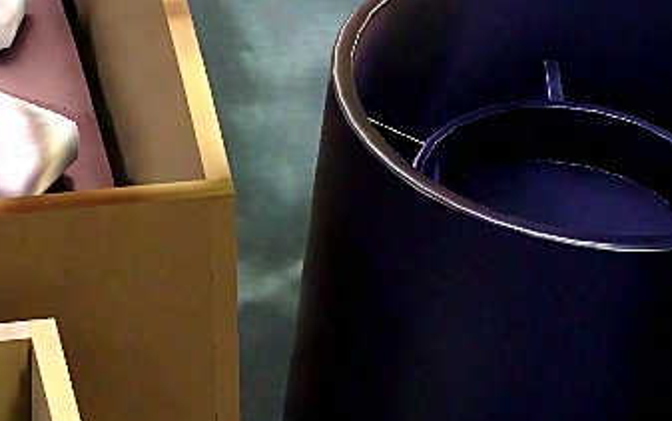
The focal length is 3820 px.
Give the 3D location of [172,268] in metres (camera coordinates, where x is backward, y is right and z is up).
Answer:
(-0.384, -0.016, -0.006)

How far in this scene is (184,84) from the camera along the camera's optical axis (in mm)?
393

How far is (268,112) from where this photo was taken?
0.493 meters

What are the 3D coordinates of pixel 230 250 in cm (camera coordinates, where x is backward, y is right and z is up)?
(-38.3, -1.1, -0.4)

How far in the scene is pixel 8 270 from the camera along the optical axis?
38.0 centimetres

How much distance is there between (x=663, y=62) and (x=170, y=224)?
0.077 metres

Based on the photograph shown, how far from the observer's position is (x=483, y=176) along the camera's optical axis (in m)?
0.429

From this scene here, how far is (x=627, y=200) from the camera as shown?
42.8 centimetres

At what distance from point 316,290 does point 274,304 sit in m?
0.048

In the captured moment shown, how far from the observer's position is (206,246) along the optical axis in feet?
1.254

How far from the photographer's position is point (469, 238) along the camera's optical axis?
1.274 ft

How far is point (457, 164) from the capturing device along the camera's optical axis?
0.427 meters

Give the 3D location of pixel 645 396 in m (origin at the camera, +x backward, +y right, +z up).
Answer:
(-0.397, 0.032, -0.019)

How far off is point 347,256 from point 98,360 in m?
0.030

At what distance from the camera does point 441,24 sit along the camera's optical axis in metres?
0.427
